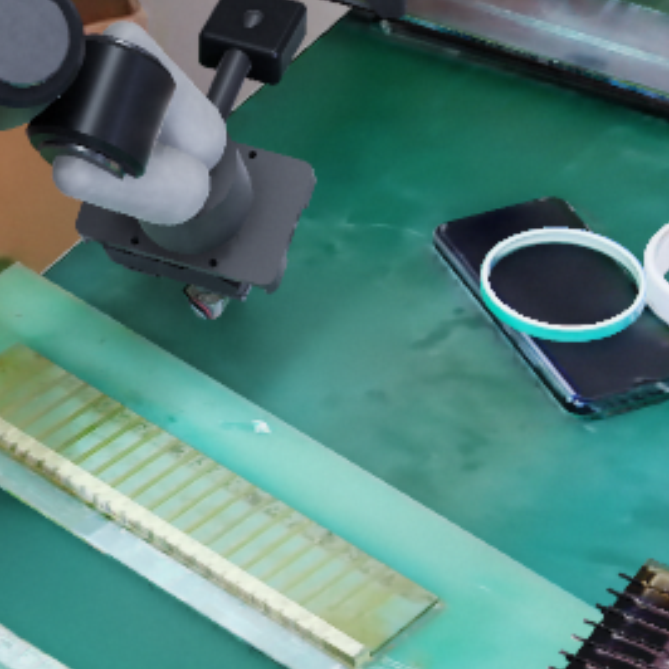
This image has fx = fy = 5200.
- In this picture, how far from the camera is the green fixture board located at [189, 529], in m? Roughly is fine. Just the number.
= 2.4
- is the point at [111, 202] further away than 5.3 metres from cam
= No
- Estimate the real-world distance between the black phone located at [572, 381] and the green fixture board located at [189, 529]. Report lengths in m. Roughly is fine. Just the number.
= 0.2
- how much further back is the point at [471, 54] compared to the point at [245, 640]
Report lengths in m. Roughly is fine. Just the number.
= 0.4
